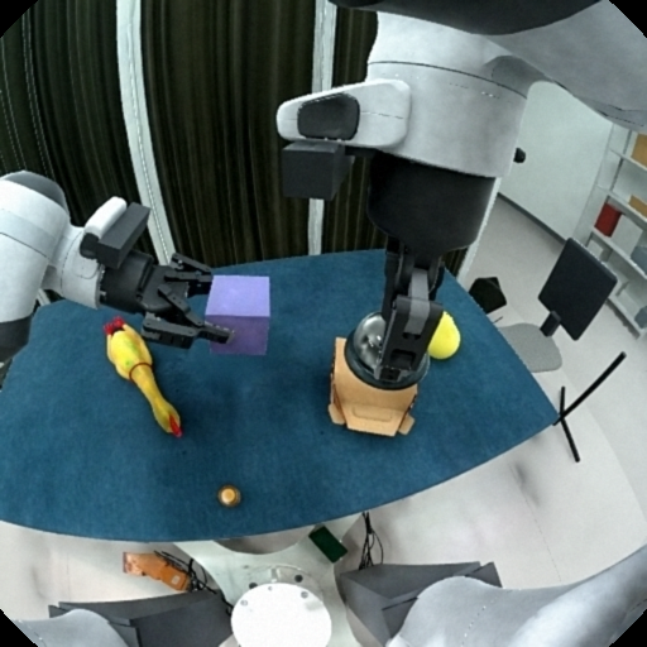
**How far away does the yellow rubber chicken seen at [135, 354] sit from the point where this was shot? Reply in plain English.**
The distance between the lens and the yellow rubber chicken seen at [135, 354] is 0.454 m.

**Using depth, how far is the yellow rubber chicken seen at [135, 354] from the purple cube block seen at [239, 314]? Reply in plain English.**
In the real scene, the yellow rubber chicken seen at [135, 354] and the purple cube block seen at [239, 314] are separated by 0.285 m, point to point.

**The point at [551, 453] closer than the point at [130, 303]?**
no

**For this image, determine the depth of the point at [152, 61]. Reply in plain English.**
Judging by eye, the point at [152, 61] is 0.439 m from the camera.

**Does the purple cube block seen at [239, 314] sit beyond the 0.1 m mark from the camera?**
yes

